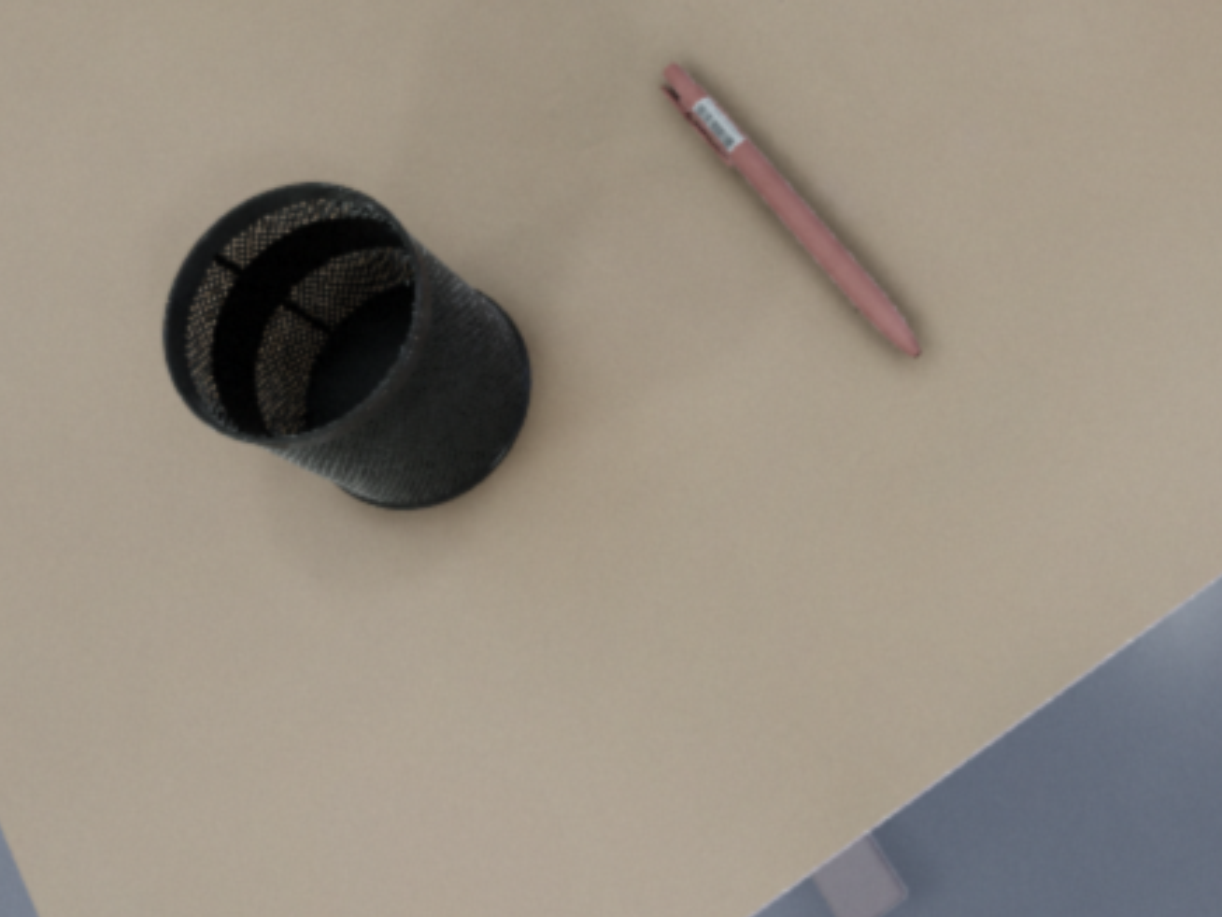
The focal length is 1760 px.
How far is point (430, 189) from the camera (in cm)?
64.5
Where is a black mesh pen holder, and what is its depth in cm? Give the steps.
Position in the image: (379, 436)
Opposite edges: (185, 260), (521, 428)
Size in the image = √((521 - 185)² + (428 - 260)²) = 376 px
True size ≈ 12.4 cm
Distance from the camera = focal length · true size / size in the image = 1760 · 12.4 / 376 = 58.0 cm
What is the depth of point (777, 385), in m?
0.598
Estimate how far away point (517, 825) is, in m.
0.562
